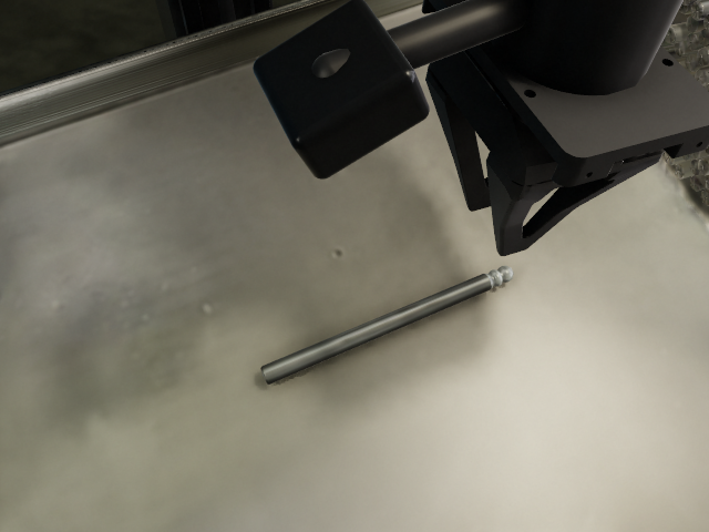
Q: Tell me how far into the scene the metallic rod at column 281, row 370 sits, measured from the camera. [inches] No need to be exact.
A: 14 in
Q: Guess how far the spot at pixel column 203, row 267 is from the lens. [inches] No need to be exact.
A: 16 in
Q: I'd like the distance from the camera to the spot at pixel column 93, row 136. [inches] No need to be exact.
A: 17 in
